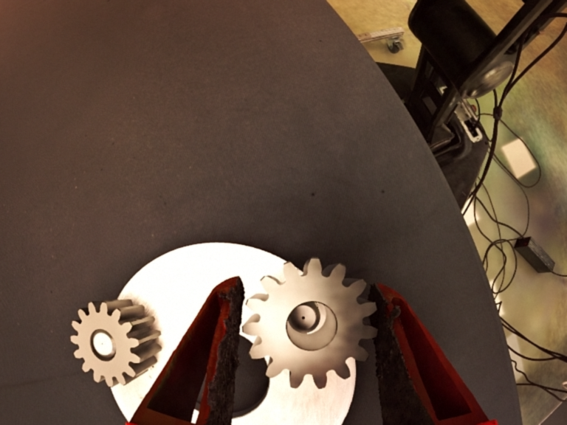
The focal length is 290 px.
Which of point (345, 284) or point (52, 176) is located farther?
point (52, 176)

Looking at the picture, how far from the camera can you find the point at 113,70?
18.0cm

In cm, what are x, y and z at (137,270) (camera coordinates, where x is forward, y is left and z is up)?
(14.9, 8.2, -3.2)

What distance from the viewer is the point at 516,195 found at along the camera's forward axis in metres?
1.078

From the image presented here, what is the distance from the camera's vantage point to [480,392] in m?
0.130

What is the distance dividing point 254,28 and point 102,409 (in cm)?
27.8

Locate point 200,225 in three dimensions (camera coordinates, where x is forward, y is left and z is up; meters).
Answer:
(0.154, 0.045, -0.007)

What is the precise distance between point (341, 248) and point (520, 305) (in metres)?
1.374

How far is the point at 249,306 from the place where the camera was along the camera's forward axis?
3.35 inches

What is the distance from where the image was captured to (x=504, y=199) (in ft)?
3.523

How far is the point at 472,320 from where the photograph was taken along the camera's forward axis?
0.461 ft

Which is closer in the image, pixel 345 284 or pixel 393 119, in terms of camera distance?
pixel 345 284

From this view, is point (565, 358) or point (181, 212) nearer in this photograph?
point (181, 212)

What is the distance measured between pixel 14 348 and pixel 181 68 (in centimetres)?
24.1

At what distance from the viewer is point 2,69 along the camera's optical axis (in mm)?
193

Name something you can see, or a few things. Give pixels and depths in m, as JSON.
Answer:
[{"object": "silver gear", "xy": [294, 291], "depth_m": 0.086}, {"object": "charger", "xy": [534, 249], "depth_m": 0.931}]

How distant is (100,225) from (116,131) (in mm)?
63

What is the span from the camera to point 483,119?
3.800 feet
